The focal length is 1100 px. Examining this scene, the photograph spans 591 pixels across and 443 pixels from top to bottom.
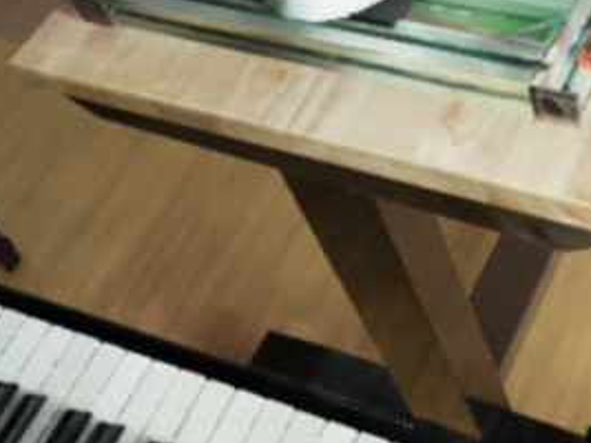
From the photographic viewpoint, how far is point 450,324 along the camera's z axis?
3.761 ft

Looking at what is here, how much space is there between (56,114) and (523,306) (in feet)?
3.684

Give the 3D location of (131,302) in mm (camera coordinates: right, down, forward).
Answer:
(-261, 128, 1834)

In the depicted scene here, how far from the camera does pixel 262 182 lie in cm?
190.1

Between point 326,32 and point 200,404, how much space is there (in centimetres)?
31.1

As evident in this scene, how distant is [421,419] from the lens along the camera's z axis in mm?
1360

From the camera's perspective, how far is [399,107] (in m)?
0.857

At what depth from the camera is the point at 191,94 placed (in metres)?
0.940

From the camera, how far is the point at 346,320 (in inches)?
66.02

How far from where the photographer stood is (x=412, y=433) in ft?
2.317

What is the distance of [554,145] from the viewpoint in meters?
0.788

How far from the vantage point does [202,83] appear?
94.4cm

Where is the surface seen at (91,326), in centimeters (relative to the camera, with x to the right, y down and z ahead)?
(-14.9, 7.6, 84.5)

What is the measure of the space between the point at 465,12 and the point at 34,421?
0.444 m

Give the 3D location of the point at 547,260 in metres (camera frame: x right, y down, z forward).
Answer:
(0.332, 0.052, 1.438)
